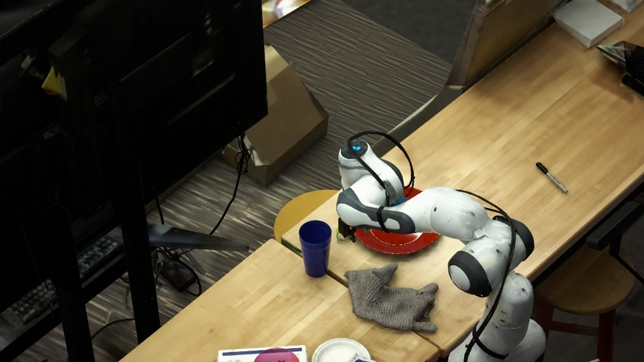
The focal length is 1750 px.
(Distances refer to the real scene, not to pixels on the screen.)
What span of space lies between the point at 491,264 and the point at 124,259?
1.524 meters

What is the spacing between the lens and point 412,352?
178.85 inches

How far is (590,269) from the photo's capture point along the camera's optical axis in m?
5.147

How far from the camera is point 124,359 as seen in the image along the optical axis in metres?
4.541

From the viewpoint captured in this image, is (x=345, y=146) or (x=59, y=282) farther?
(x=59, y=282)

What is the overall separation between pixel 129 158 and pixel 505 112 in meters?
1.125

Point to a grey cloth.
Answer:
(373,282)

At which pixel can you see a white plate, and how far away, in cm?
[336,346], 453.9 cm

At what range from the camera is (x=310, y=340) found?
4574mm

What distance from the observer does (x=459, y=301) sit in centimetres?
465.9

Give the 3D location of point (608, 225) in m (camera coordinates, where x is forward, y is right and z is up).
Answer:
(4.104, 0.672, -0.104)

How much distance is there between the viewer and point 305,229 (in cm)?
467.7

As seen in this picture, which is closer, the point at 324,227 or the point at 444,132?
the point at 324,227

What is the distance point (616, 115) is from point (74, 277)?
1644 mm

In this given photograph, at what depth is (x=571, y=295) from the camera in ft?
16.665

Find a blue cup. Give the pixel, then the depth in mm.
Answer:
(321, 234), 4696 mm

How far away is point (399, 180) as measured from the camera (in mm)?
4265

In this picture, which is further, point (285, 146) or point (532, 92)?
point (285, 146)

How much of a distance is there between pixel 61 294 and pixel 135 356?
47.6 cm

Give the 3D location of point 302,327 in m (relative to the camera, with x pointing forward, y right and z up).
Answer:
(4.607, -0.052, -0.385)
